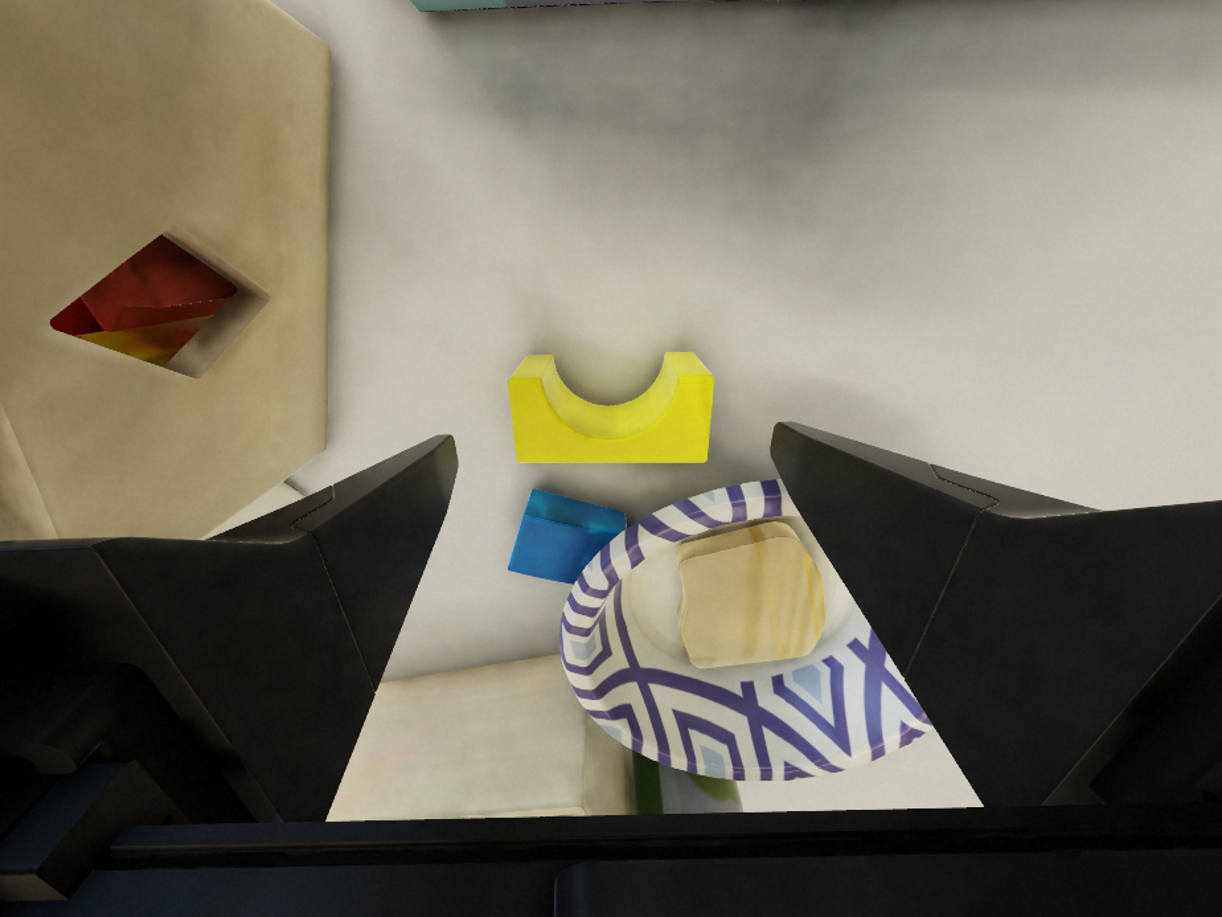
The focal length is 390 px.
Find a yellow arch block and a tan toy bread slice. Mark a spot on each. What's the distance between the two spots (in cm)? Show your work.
Yellow arch block: pixel (548, 425), depth ≈ 12.0 cm
Tan toy bread slice: pixel (755, 567), depth ≈ 15.8 cm
Offset across the image ≈ 9.9 cm
Depth offset = 15.8 - 12.0 = 3.8 cm
Distance = √(offset across the image² + depth offset²) = √(9.9² + 3.8²) = 10.6 cm
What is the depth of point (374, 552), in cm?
7.2
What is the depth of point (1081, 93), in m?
0.11
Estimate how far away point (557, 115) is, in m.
0.12
